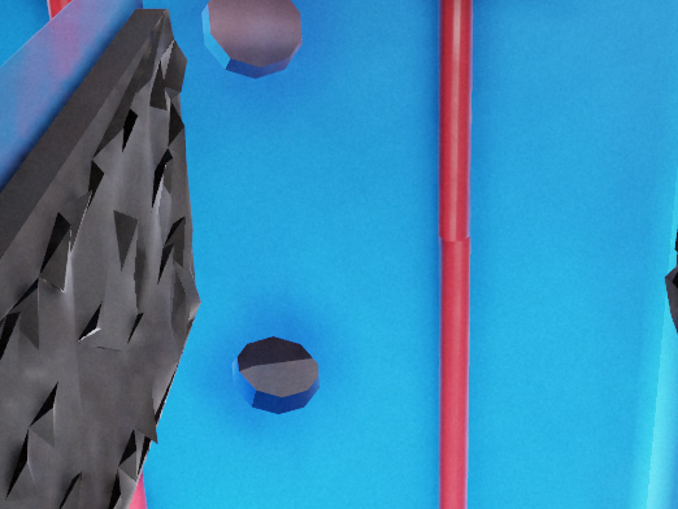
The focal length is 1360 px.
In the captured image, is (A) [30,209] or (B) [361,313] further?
(B) [361,313]

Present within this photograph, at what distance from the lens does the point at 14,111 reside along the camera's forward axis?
0.070m

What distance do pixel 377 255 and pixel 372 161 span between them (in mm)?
11

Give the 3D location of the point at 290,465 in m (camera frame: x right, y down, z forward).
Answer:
(-0.006, 0.026, 0.167)

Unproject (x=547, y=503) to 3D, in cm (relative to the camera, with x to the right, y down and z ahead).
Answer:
(2.6, 3.1, 16.7)

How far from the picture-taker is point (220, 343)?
161 millimetres

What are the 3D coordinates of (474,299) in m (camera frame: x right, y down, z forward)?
(0.016, 0.005, 0.156)

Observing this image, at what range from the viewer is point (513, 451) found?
0.538 feet

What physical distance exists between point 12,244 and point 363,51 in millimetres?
91

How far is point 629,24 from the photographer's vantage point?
0.141 m

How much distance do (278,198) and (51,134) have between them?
0.084 meters

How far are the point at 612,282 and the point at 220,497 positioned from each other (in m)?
0.056

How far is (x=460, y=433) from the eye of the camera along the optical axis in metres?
0.160

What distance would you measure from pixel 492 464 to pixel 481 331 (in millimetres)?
19

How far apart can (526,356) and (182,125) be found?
0.259ft

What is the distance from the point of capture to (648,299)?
0.154m

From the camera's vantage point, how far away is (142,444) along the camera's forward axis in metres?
0.080

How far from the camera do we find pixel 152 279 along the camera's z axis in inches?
3.21

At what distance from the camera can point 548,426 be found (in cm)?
16.2
